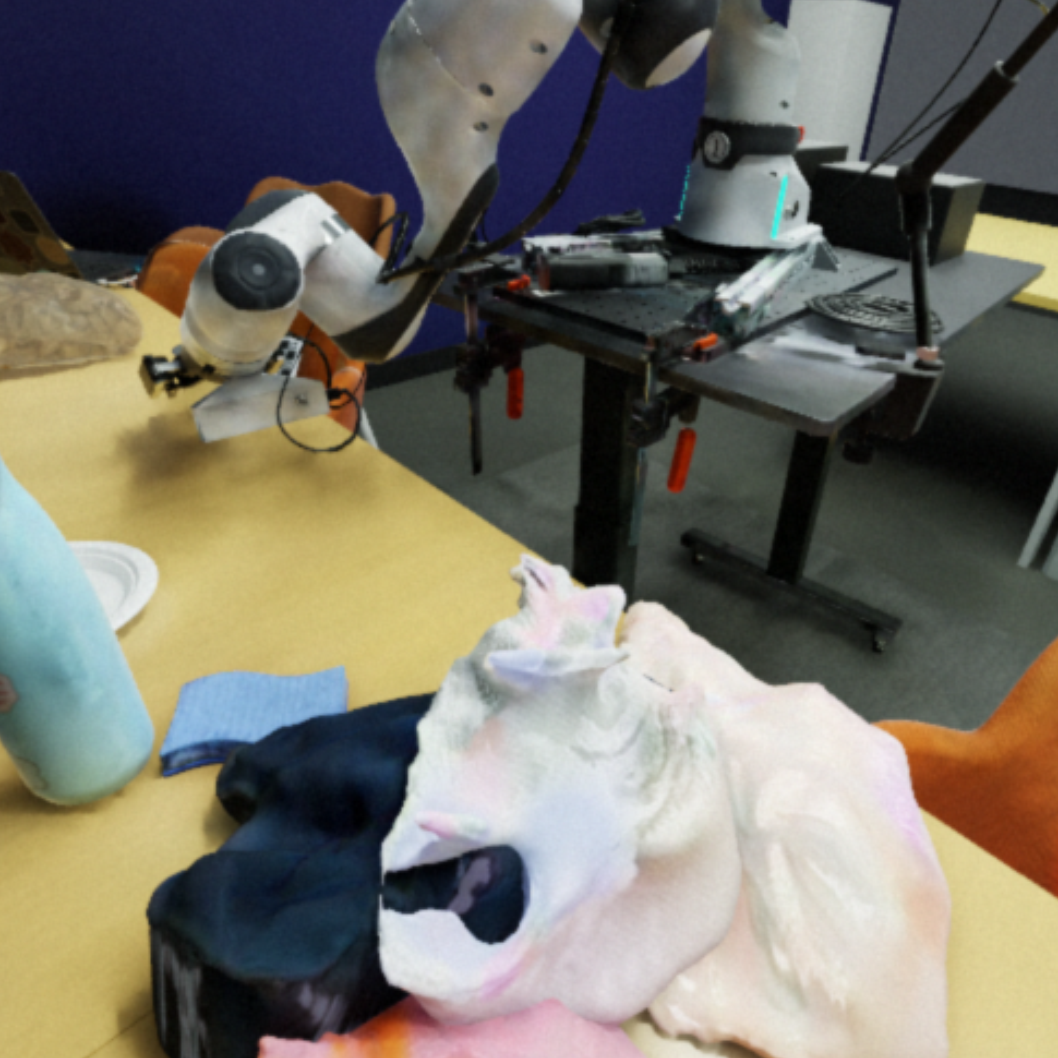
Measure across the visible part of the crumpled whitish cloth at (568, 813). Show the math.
Physical size ~ 19.1 cm
Endpoints: (410, 767), (741, 865)
Size in pixels = sqrt((741 - 410)**2 + (865 - 767)**2) = 345 px
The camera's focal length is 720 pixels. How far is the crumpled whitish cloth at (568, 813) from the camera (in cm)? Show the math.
Depth = focal length * physical size / size in pixels = 720 * 19.1 / 345 = 39.9 cm
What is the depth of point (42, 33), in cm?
175.0
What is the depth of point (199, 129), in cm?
206.3
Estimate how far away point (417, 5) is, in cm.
54.2
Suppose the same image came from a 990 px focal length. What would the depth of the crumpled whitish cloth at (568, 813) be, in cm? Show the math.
Depth = focal length * physical size / size in pixels = 990 * 19.1 / 345 = 54.8 cm
